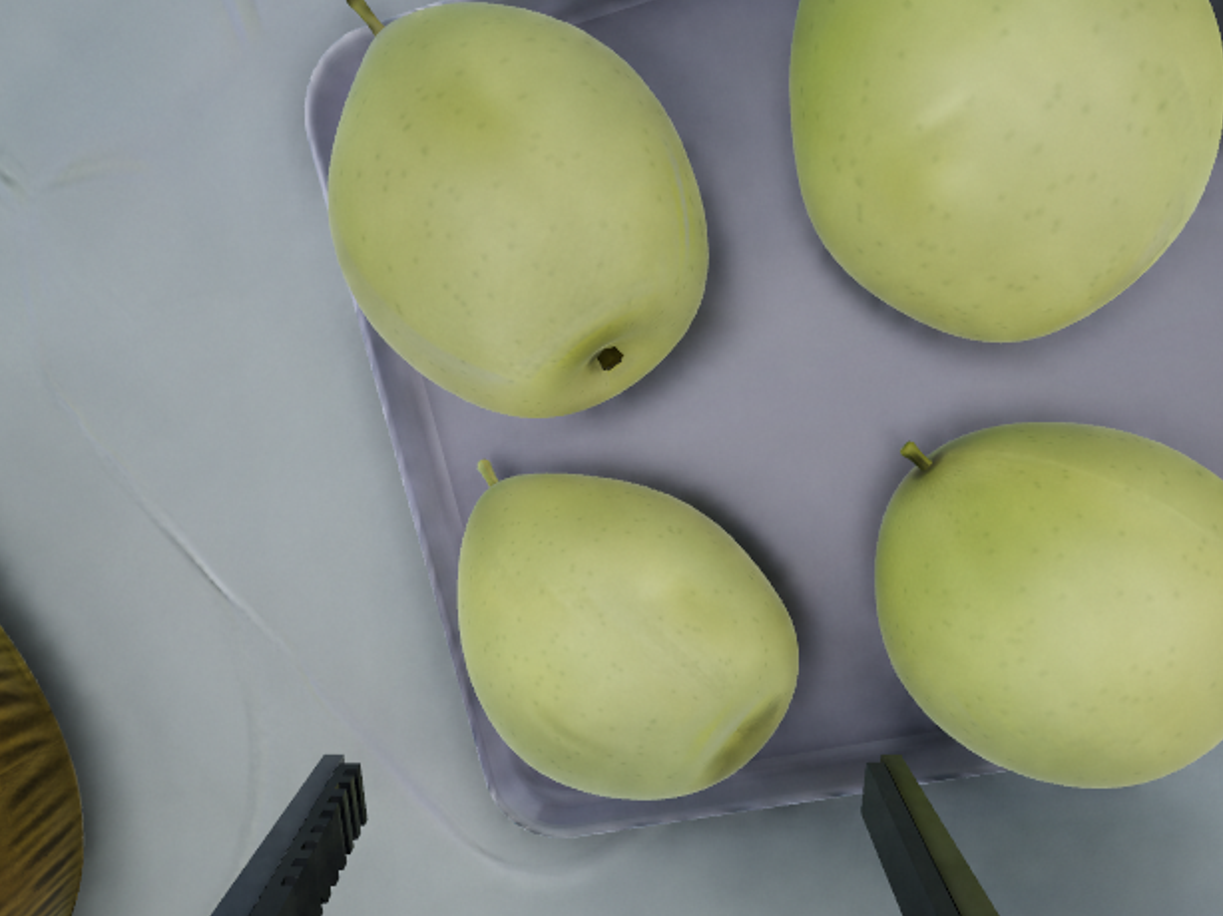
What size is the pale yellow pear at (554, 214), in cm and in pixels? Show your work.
Real span: about 7.4 cm
Edges: (326, 191), (706, 230)
Apparent span = sqrt((706 - 326)^2 + (230 - 191)^2) = 382 px
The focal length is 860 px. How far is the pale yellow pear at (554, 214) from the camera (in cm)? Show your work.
Depth = focal length * real span / apparent span = 860 * 7.4 / 382 = 16.7 cm
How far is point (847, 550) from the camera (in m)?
0.231
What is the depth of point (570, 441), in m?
0.234
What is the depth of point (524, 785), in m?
0.256
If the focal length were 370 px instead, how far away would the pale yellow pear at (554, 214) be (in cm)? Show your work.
Depth = focal length * real span / apparent span = 370 * 7.4 / 382 = 7.2 cm
